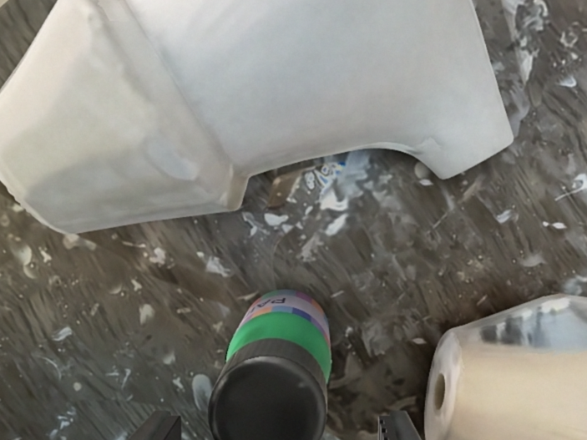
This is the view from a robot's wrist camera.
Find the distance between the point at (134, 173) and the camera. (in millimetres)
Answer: about 149 mm
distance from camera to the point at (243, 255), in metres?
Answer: about 0.217 m
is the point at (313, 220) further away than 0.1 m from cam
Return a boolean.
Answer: true
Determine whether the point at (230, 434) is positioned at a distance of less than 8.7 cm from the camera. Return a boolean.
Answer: false
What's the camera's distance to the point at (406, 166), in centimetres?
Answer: about 21.1 cm
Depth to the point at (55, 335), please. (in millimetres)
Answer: about 224 mm
